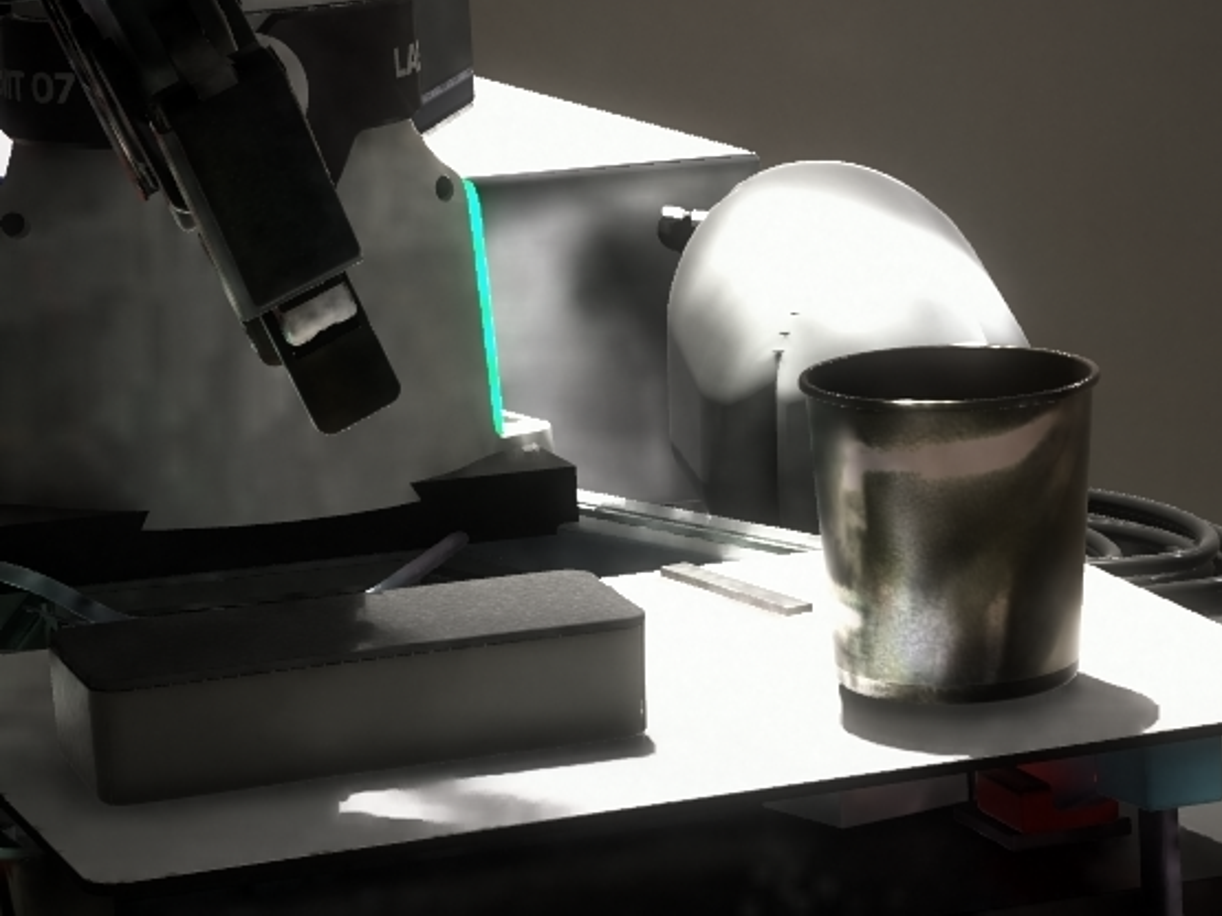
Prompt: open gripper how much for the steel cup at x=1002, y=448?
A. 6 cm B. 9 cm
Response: A

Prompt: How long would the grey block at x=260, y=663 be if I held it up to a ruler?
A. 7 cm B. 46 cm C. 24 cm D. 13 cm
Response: D

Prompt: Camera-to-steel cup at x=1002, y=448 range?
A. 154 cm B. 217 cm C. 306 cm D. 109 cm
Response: D

